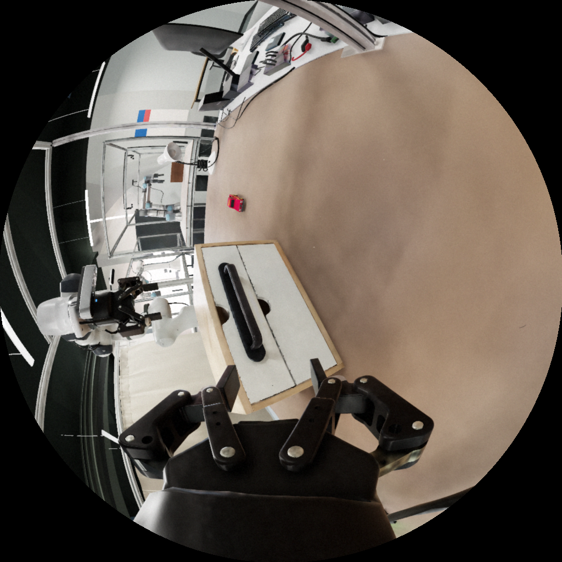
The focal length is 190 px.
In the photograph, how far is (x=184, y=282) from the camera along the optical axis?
143.0cm

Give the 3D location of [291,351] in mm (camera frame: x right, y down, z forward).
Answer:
(18, 123, 323)

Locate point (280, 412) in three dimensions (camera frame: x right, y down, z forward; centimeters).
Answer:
(-0.3, 51.4, 63.8)

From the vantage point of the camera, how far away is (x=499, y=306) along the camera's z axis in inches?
4.55

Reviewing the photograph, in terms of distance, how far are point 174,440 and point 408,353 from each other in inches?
11.51

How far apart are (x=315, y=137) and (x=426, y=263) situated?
12.44 inches

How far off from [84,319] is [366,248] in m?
0.545

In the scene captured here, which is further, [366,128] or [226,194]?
[226,194]

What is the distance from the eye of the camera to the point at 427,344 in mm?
201

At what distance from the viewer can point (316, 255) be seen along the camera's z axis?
378 mm

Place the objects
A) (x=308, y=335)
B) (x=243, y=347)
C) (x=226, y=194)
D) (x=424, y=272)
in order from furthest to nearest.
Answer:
(x=226, y=194) → (x=308, y=335) → (x=243, y=347) → (x=424, y=272)

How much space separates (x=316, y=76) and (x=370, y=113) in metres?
0.212

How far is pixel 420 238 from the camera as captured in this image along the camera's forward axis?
0.200m

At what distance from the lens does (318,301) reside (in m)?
0.390

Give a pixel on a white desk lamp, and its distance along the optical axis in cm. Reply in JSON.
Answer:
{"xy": [175, 152], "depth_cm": 78.5}

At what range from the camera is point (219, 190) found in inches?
36.08

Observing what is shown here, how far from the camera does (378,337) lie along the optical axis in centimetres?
27.4

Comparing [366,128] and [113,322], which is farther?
[113,322]
